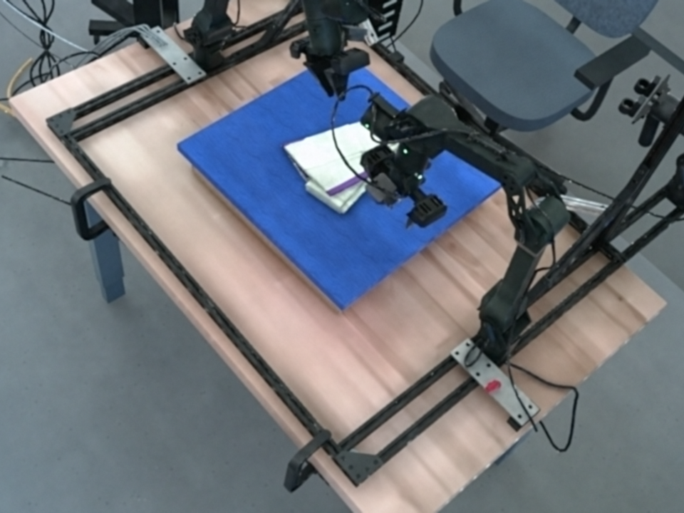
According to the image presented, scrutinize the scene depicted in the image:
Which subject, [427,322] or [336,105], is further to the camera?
[427,322]

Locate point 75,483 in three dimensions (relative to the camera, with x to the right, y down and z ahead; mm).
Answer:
(-697, 593, 2220)

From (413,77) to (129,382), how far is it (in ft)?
3.830

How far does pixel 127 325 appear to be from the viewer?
2.494m

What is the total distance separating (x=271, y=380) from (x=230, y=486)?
872 millimetres

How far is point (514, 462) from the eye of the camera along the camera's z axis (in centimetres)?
240.4

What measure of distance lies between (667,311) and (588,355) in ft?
4.174

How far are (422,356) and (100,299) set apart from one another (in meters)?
1.281

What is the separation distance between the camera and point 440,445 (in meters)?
1.499

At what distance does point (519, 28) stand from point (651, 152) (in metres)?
1.332

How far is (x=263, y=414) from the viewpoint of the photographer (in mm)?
2391

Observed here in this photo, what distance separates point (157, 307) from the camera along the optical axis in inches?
99.96

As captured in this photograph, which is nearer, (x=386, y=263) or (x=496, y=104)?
(x=386, y=263)

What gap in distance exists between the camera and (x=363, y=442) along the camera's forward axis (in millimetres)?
1485

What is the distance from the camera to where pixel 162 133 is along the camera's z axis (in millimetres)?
1818

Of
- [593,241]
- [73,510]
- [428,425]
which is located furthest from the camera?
[73,510]

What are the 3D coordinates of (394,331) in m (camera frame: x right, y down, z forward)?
(0.100, 0.144, 1.616)

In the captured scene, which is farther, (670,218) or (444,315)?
(670,218)

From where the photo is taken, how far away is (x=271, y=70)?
196.1cm

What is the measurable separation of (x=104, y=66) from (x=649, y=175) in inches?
46.76

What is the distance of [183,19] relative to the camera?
324.4 centimetres

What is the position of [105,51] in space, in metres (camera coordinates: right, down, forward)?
(-0.588, -0.508, 2.107)

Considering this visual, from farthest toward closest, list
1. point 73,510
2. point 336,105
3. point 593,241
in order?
point 73,510 → point 593,241 → point 336,105
